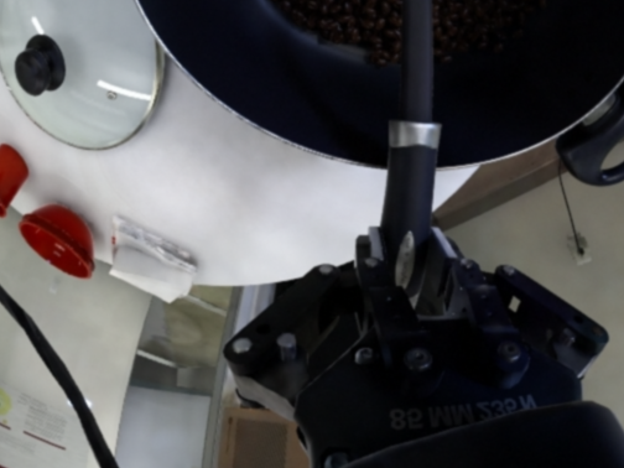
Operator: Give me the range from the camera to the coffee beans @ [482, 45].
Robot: about 157 mm
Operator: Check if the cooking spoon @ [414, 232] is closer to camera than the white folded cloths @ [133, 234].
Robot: yes
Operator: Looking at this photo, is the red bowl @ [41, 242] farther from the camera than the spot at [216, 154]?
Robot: yes
